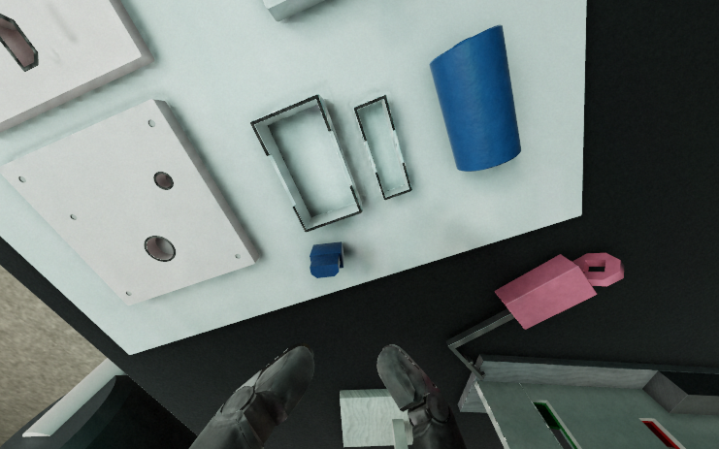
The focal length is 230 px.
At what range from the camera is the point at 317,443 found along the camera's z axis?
0.278 m

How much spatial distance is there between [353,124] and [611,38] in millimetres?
150

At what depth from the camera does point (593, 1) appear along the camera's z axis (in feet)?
0.398

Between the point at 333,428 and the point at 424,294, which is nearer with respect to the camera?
the point at 424,294

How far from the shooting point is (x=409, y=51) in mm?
122

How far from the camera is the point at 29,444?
280 millimetres

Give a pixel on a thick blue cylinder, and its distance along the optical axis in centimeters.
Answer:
[461, 95], 10.6 centimeters

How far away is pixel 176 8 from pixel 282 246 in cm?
13.9

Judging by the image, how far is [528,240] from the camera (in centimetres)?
17.6

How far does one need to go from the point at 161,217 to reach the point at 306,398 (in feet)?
0.732

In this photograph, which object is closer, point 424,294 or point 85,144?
point 85,144

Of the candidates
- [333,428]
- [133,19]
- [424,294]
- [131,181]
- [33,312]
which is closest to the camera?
[133,19]

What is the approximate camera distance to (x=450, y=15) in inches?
4.60

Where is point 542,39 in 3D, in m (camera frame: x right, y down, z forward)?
(0.097, -0.098, 0.122)

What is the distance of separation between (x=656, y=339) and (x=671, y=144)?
0.640 ft

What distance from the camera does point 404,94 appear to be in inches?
5.12

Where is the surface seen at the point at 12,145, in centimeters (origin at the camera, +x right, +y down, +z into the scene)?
(-20.6, -4.7, 13.5)

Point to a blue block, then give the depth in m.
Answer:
(321, 263), 0.143 m

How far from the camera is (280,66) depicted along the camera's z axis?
0.123m
